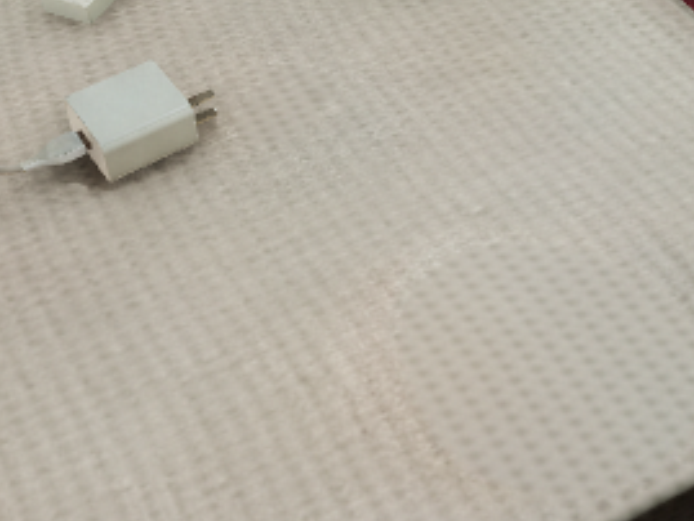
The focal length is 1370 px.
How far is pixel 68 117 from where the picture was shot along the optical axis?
722mm

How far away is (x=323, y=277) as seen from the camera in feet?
2.141

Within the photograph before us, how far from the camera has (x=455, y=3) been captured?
78.3 centimetres

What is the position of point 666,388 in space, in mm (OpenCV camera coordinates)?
(139, 55, 596)

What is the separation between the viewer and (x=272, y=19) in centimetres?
78.5

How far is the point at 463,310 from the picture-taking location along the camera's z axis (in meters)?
0.633

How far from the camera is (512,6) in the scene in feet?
2.551

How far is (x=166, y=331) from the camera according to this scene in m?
0.638

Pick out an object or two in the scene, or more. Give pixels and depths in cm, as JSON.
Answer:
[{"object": "white charger plug", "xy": [143, 119], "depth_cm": 69.3}]

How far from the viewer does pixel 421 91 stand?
2.409 ft

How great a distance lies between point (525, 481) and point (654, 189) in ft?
0.592

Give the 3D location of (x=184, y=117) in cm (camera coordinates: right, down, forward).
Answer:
(-8.2, -7.3, 69.9)
